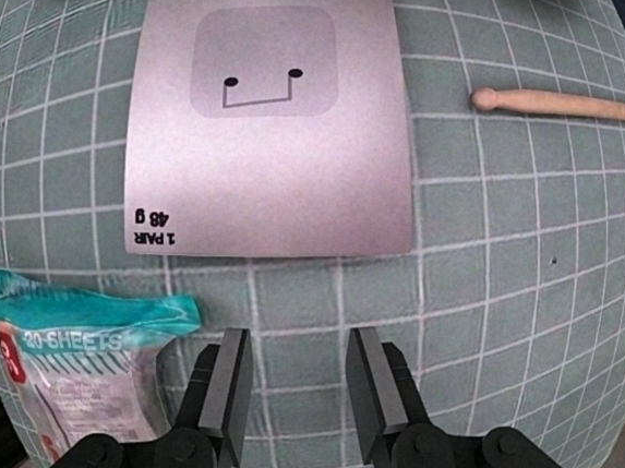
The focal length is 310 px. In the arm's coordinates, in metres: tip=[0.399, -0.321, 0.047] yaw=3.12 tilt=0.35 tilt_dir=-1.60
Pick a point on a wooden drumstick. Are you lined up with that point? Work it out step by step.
Wooden drumstick: at (624, 110)
Going straight down, the gripper lands at: (296, 297)
Offset right in the image ≈ 0.284 m
Offset up in the image ≈ 0.129 m
Image right, in the arm's axes = (cos(yaw), sin(yaw)) = (cos(3.12), sin(3.12)) = (-1.000, 0.022)
Image up, in the arm's axes = (-sin(yaw), cos(yaw)) = (-0.022, -1.000)
Move = offset right × image right + offset up × image up = 0.284 × (-1.000, 0.022) + 0.129 × (-0.022, -1.000) = (-0.287, -0.123) m
Target = tip + move = (0.399, -0.321) + (-0.287, -0.123) = (0.112, -0.444) m
Distance to move = √((-0.287)² + (-0.123)²) = 0.312 m
Lined up (within 0.02 m)? 0.312 ≥ 0.02, so no
